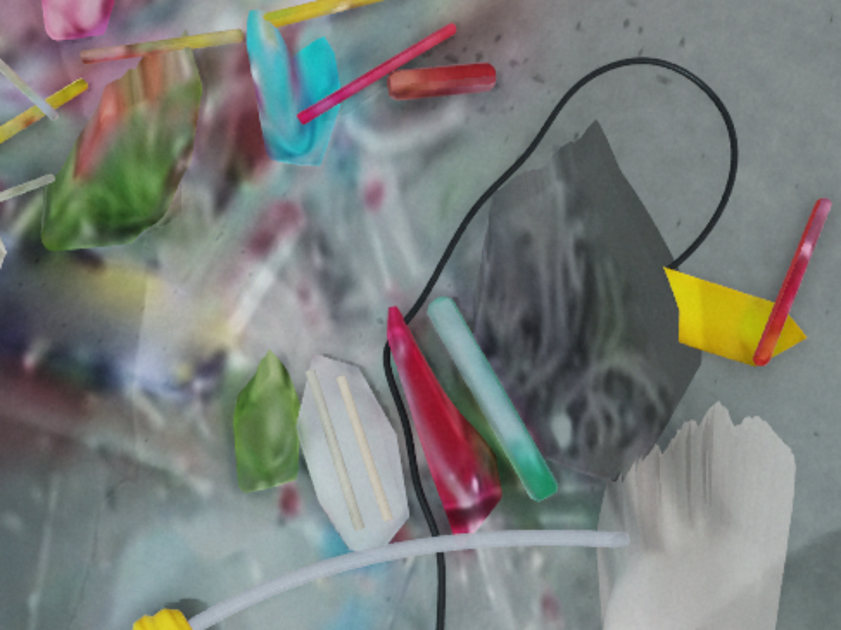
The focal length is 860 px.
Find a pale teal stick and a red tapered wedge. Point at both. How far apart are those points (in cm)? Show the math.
Pale teal stick: at (498, 406), depth ≈ 41.3 cm
Red tapered wedge: at (465, 492), depth ≈ 40.3 cm
Offset in the image plane ≈ 4.4 cm
Depth offset = 41.3 - 40.3 = 1.0 cm
Distance = sqrt(offset in the image plane^2 + depth offset^2) = sqrt(4.4^2 + 1.0^2) = 4.5 cm
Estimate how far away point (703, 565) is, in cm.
38.9
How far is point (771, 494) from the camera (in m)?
0.42
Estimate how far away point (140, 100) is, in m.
0.45
